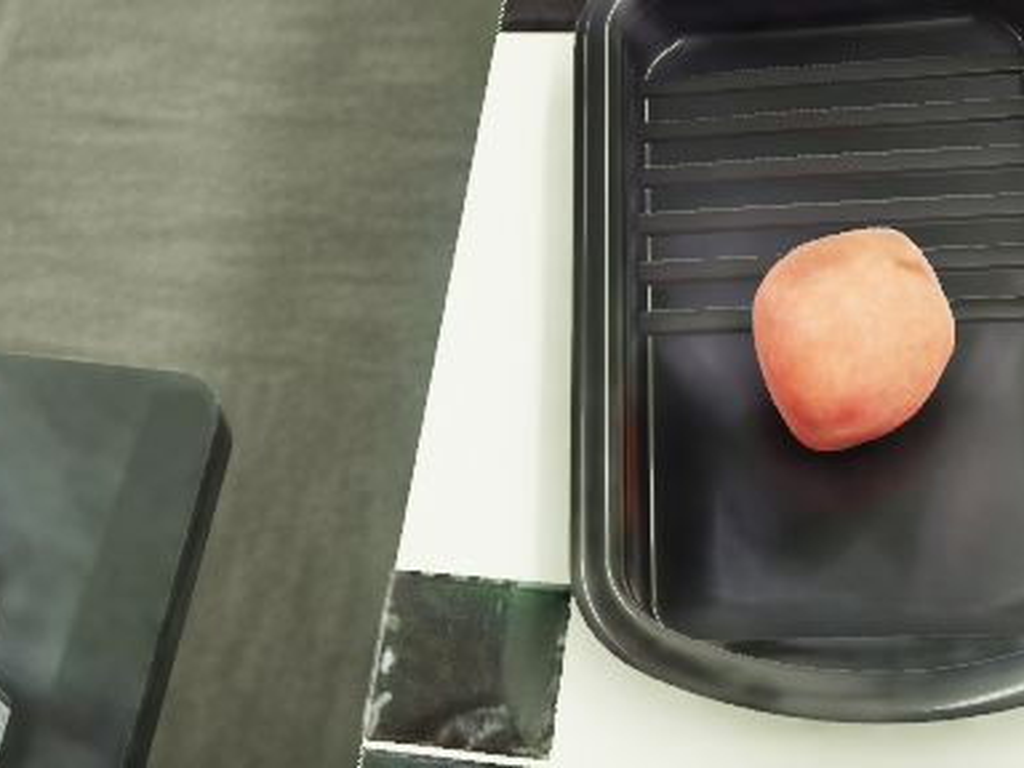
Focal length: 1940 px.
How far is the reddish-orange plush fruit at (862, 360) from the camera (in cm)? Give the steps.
Actual size ≈ 5.4 cm
Endpoints: (821, 237), (886, 431)
Size in pixels = sqrt((886 - 821)^2 + (431 - 237)^2) = 205 px
Depth = focal length * actual size / size in pixels = 1940 * 5.4 / 205 = 51.1 cm
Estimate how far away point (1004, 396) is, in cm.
53.1
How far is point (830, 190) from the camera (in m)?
0.572
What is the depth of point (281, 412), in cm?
146.6
